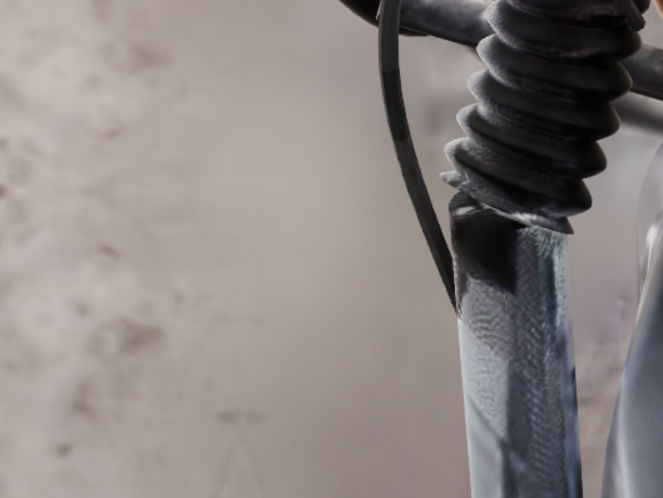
what is distance between the rubber fork boot seen at (527,128) and the surface at (530,47)
(A) 1.7 cm (B) 1.0 cm (C) 3.0 cm (D) 0.6 cm
C
I'd like the distance from the camera to the surface at (534,282).
(A) 13.7 cm (B) 27.8 cm (C) 56.5 cm (D) 114.8 cm
D
Tell me the distance between the camera and the rubber fork boot seen at (527,128).
(A) 112.9 cm (B) 226.0 cm
A
